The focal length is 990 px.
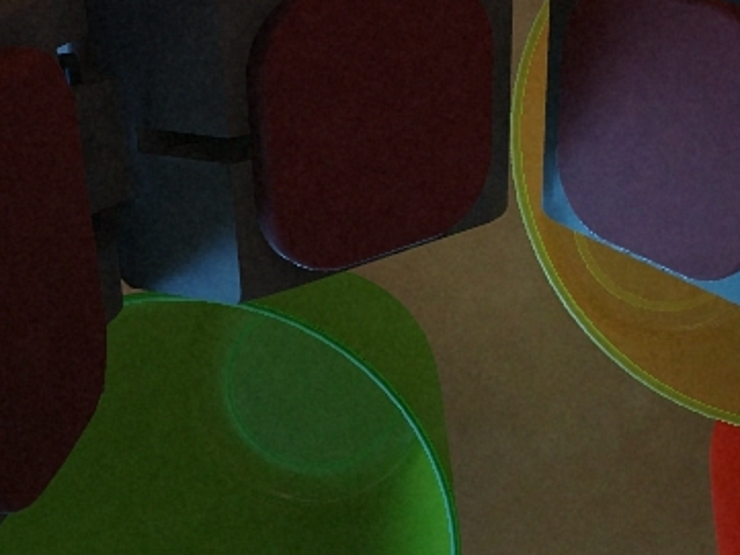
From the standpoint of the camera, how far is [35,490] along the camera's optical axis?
7.8cm

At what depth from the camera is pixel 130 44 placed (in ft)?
0.332

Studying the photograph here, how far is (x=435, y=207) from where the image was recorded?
0.117m

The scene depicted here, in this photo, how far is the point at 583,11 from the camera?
109 millimetres

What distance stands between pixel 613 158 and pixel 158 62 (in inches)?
1.95

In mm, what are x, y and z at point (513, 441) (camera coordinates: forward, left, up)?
(230, -34, -38)

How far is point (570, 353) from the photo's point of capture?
224 mm

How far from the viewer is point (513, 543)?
23.5cm

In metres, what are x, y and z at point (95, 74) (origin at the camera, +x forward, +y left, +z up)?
(0.104, 0.026, 0.020)

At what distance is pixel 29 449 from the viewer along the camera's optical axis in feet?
0.252

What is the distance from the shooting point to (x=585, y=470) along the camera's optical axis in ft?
0.750

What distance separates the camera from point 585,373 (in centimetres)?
22.4

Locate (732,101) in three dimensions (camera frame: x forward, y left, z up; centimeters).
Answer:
(9.4, -3.7, 1.8)

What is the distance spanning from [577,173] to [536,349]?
0.370 feet
